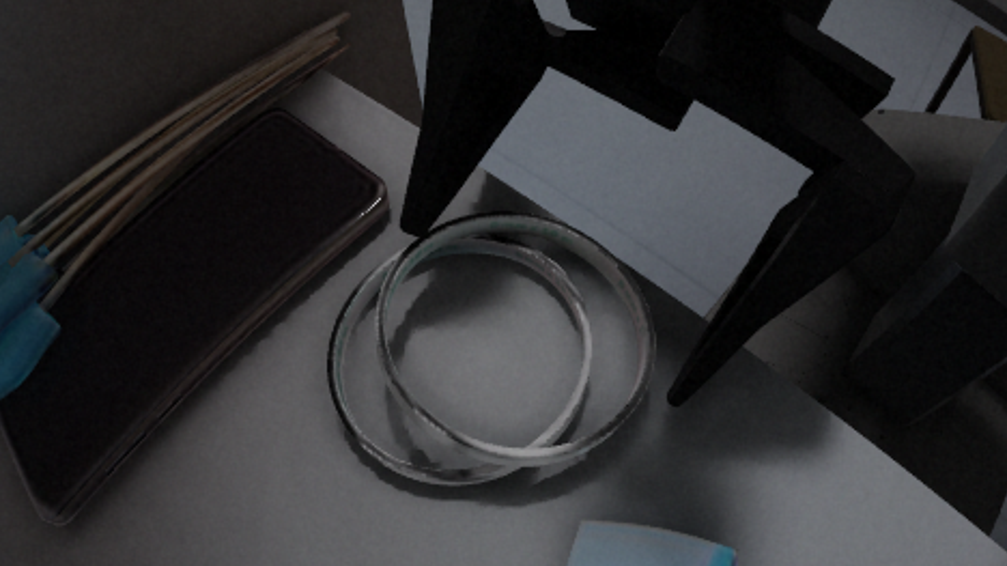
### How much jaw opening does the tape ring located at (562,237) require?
Approximately 82mm.

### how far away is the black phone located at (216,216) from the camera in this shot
Approximately 205mm.

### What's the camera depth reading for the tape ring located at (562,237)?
Approximately 198mm.

